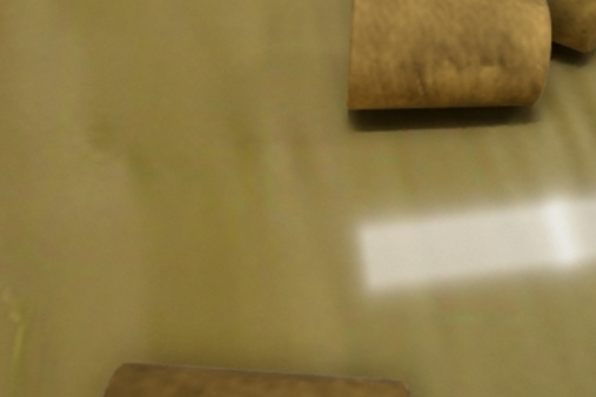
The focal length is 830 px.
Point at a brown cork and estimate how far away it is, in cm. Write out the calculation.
Position in the image: (461, 28)
Edges: (349, 38), (551, 49)
Apparent span = sqrt((551 - 349)**2 + (49 - 38)**2) = 202 px
Real span ~ 3.0 cm
Distance = focal length * real span / apparent span = 830 * 3.0 / 202 = 12.3 cm
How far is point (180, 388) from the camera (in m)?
0.08
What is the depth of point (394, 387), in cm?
8.6
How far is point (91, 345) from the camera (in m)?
0.11
